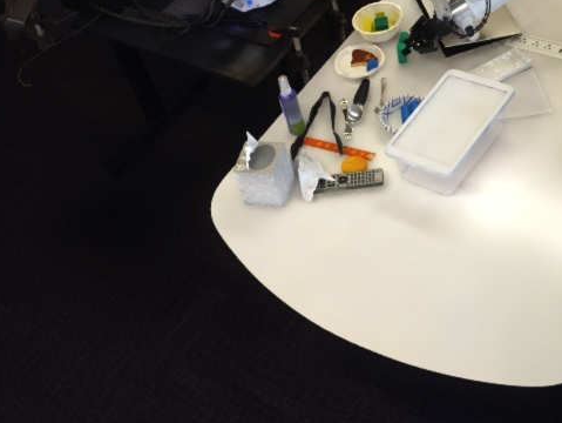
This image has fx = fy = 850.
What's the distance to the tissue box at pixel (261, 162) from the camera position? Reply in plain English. The tissue box at pixel (261, 162) sits about 2.2 metres away.
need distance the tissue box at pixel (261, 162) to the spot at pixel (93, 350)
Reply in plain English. Estimated: 1.2 metres.
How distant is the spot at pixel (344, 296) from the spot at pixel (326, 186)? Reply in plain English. I get 0.3 metres.
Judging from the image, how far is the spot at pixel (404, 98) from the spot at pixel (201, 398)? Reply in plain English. Best guess: 1.2 metres.
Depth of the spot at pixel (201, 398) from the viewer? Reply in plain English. The camera is 2.8 metres from the spot at pixel (201, 398).
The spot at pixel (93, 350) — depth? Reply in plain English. I'd say 3.0 metres.
